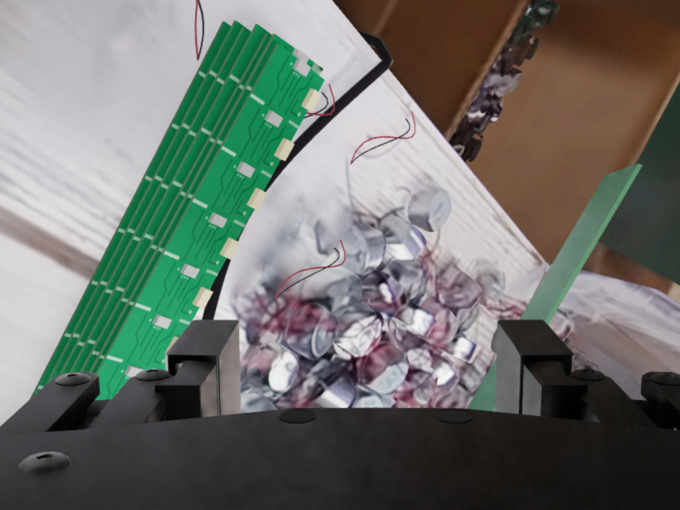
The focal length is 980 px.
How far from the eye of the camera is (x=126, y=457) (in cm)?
9.1

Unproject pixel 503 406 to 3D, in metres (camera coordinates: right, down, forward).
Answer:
(0.025, 0.023, 0.150)

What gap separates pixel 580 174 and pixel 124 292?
0.700 m

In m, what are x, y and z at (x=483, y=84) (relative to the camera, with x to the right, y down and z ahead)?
(0.142, -0.169, 0.973)

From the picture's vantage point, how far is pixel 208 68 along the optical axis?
1.241 ft

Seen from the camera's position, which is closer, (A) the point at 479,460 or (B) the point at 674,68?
(A) the point at 479,460

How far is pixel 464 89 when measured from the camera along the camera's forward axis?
70.8cm

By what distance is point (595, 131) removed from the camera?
0.987 metres

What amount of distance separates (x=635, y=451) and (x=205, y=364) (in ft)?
0.207

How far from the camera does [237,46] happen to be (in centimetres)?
37.0

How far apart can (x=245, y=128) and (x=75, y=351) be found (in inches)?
4.16

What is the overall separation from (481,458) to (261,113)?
28.8 centimetres

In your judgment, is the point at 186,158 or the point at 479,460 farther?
the point at 186,158

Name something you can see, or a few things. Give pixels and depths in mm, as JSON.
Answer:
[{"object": "loose grey motor", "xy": [273, 358], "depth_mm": 452}, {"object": "circuit board strip", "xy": [277, 104], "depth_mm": 370}]

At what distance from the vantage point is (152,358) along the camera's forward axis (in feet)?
1.239

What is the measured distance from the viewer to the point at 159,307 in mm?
370

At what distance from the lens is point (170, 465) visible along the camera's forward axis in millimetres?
88

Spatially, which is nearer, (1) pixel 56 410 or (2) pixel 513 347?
(1) pixel 56 410
